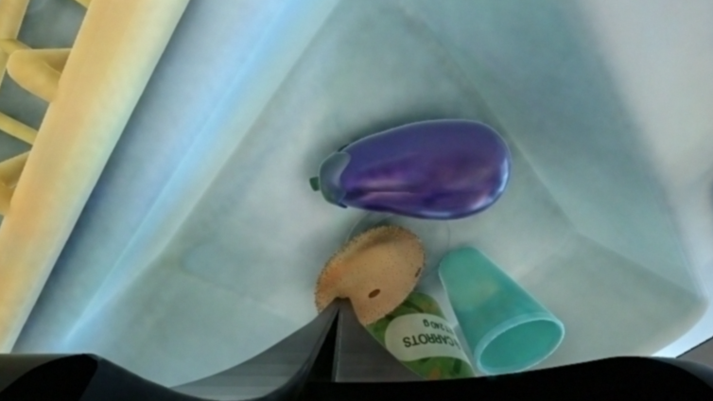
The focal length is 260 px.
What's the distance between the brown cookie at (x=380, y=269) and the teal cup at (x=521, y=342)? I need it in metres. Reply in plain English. 0.085m or so.
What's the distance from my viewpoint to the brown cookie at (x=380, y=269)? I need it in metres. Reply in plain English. Looks like 0.112m.
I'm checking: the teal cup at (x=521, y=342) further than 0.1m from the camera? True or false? True.
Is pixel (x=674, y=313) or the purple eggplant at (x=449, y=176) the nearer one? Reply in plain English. The nearer one is the purple eggplant at (x=449, y=176).
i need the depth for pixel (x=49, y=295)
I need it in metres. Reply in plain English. The camera is 0.062m from pixel (x=49, y=295).
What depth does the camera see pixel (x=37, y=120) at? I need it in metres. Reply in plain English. 0.090m, roughly.
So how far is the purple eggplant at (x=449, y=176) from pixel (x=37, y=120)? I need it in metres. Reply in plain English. My estimate is 0.141m.
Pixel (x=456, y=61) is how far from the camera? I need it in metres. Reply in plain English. I'd say 0.100m.
